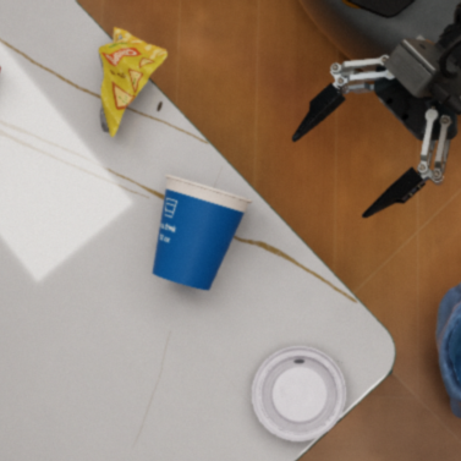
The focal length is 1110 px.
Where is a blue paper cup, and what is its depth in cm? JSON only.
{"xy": [188, 245], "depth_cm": 104.7}
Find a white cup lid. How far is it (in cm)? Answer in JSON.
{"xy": [297, 385], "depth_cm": 107.9}
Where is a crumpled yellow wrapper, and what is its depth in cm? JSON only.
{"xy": [122, 59], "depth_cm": 111.6}
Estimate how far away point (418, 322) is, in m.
1.84
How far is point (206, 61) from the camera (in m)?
1.94
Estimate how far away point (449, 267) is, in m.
1.86
